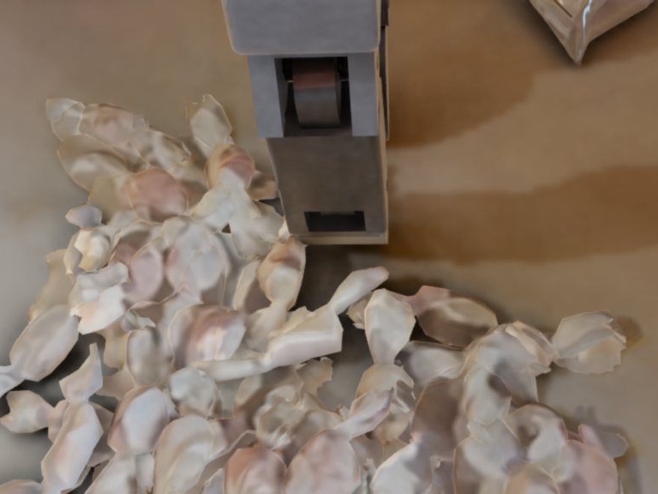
1. Next: the point at <102, 210> or the point at <129, 472>, which is closer to the camera?
the point at <129, 472>
2. What's the distance to the loose white candy seen at <319, 334> from the camera position?
approx. 47.6 centimeters
3. Quick one: depth of the point at <485, 472>?
approx. 45.0 centimeters
4. If I'm looking through this camera, how far away is the point at <180, 195>?
approx. 52.2 centimeters
